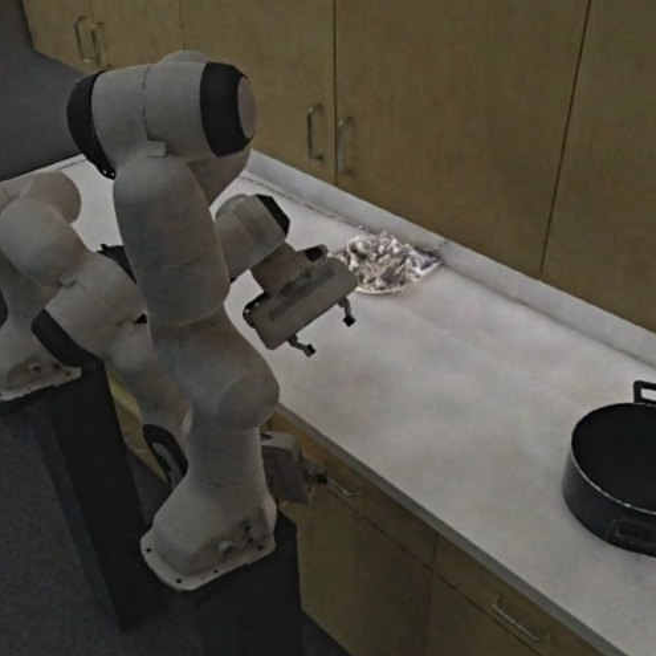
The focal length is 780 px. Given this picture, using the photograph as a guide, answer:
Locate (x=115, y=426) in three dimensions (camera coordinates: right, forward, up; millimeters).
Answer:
(-469, 1709, -217)

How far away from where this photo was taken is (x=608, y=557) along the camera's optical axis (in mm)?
1196

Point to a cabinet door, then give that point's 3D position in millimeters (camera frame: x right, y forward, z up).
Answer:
(456, 62), at (189, 1164, 389)

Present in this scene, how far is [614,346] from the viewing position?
160.2 centimetres

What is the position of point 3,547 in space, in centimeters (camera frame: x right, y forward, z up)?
(-96.6, 227.6, -65.4)

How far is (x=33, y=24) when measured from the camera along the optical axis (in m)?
2.125

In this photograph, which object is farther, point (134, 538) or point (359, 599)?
point (359, 599)

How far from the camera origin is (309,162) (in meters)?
1.516

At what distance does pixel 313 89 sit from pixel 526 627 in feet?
3.271

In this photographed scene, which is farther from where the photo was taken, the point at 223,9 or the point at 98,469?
the point at 98,469

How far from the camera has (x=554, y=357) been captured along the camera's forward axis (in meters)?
1.588

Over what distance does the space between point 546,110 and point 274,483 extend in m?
0.860

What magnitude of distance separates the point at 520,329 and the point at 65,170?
1444 millimetres

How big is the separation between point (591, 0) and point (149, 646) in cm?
180.2

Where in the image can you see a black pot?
(624, 456)

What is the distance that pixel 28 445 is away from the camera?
261.5 cm

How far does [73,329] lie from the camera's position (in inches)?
45.73

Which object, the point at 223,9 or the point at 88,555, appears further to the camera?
the point at 88,555

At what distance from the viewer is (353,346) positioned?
5.340ft
